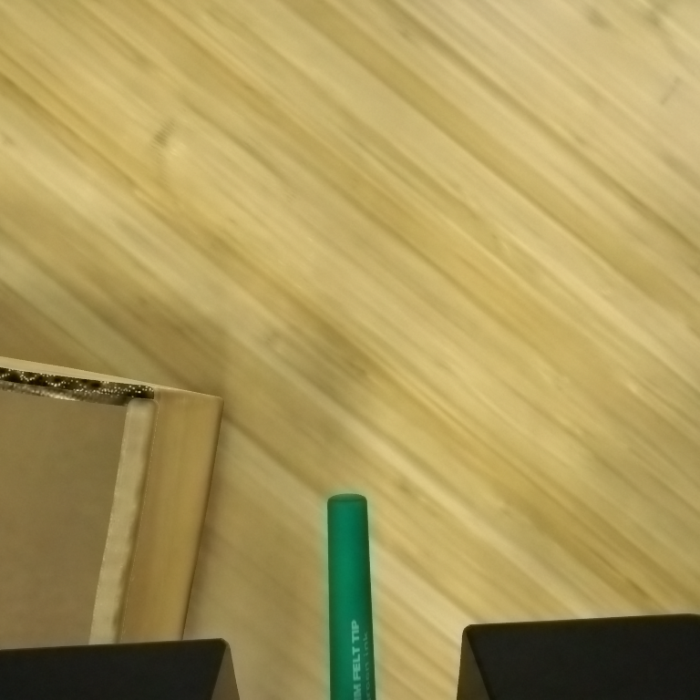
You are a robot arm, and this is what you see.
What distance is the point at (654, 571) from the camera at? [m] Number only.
0.279

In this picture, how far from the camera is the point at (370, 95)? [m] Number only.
0.287

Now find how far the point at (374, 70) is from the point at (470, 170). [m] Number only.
0.061

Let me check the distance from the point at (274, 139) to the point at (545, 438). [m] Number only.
0.172

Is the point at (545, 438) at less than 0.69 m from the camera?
yes

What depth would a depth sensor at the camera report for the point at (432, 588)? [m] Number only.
0.271

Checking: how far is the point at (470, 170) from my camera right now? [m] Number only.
0.288

